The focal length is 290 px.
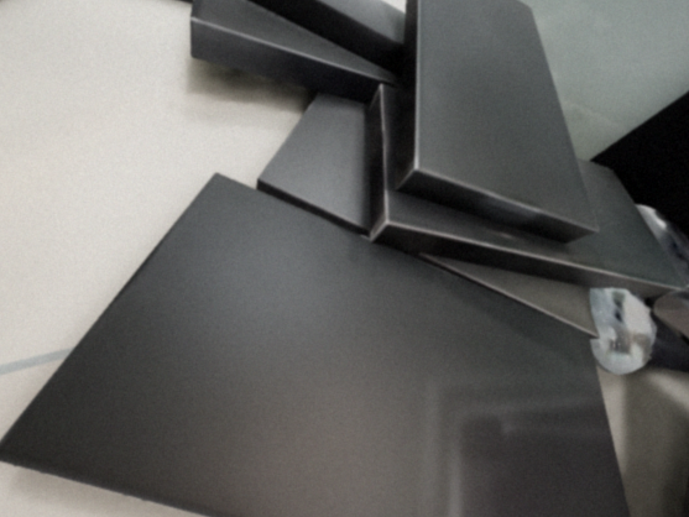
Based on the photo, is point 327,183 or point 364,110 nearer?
point 327,183

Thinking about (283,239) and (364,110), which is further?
(364,110)

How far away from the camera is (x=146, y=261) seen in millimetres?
94

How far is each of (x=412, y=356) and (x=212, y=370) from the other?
66 mm

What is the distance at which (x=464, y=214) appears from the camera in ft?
0.413

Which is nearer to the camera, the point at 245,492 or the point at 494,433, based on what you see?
the point at 245,492

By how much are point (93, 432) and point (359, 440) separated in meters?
0.068

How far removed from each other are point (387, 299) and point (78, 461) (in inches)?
3.68

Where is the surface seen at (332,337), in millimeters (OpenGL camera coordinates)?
(-4, -26, -103)

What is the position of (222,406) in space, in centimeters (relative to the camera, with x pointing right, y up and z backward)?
(-3.4, -3.9, -8.6)

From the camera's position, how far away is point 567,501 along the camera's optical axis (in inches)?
4.15

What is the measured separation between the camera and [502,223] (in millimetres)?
130

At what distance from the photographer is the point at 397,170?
0.119 metres

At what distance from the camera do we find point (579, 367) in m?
0.131

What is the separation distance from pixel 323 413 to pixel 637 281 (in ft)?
0.564

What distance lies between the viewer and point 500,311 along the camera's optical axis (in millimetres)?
131

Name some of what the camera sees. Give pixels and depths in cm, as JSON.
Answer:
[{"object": "flat dark slab", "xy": [296, 365], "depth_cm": 9.6}]

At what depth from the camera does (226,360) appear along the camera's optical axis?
90 mm
